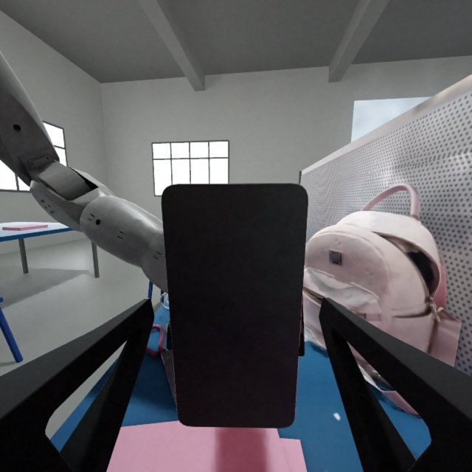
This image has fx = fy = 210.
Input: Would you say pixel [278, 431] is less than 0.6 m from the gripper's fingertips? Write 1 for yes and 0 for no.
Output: 1
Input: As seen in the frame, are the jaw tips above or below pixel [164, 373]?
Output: above
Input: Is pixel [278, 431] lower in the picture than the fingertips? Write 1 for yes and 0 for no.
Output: 1
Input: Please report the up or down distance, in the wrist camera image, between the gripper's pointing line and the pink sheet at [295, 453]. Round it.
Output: 0.24 m down
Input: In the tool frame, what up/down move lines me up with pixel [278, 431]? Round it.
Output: 0.26 m down
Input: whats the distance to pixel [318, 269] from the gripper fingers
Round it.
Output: 0.39 m
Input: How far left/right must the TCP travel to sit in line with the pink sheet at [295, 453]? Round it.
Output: 0.07 m right
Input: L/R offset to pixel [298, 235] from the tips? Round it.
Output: 0.03 m right
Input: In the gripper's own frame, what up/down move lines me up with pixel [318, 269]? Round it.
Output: 0.18 m down
